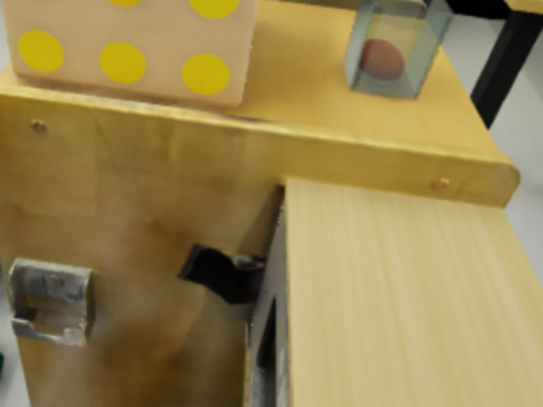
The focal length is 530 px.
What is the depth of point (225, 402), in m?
0.581
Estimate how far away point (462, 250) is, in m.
0.338
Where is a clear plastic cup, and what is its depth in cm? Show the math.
Pixel: (391, 29)
Opposite edges: (352, 29), (438, 52)
Span in pixels = √((438 - 352)² + (52 - 29)²) = 89 px
Real span ≈ 7.1 cm
Distance from the camera = focal length · real span / span in pixels = 530 · 7.1 / 89 = 42.3 cm
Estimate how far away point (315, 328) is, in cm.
28.4
